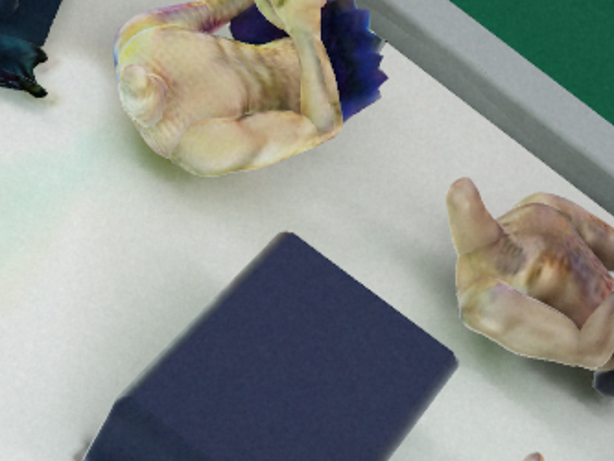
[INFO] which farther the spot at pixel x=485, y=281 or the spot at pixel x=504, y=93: The spot at pixel x=504, y=93.
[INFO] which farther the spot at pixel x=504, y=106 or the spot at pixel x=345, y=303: The spot at pixel x=504, y=106.
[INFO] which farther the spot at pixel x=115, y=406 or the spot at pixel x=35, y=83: The spot at pixel x=35, y=83.
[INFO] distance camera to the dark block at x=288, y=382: 57.5 cm.
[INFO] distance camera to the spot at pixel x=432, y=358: 60.8 cm.
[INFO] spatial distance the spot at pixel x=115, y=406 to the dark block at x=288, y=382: 5.8 cm.
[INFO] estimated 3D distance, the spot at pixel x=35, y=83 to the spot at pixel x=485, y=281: 17.5 cm.
